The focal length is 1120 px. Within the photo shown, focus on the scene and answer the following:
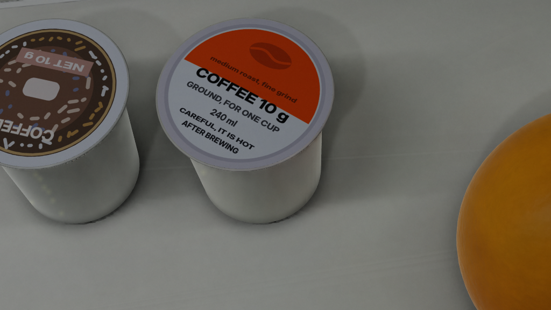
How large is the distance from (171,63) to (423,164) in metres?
0.09

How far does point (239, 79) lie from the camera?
306mm

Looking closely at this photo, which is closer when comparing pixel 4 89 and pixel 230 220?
pixel 4 89

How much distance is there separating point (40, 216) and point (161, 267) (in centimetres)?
4.3

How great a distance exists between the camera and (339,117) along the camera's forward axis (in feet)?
1.16

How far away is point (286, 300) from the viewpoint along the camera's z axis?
0.33m

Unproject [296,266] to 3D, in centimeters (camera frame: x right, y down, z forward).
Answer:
(0.6, 3.3, 33.0)

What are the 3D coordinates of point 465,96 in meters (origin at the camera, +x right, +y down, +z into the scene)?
(0.060, -0.018, 0.353)

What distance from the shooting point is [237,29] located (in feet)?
1.03

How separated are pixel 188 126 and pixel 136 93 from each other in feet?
0.22

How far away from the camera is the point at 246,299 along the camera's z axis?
0.33 metres

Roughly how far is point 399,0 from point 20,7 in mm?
130

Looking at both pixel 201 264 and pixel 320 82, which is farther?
pixel 201 264

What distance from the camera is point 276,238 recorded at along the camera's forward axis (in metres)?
0.34

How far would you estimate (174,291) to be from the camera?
330 mm

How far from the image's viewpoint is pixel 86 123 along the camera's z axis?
30.3 centimetres

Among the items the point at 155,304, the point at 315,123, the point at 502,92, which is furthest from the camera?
the point at 502,92
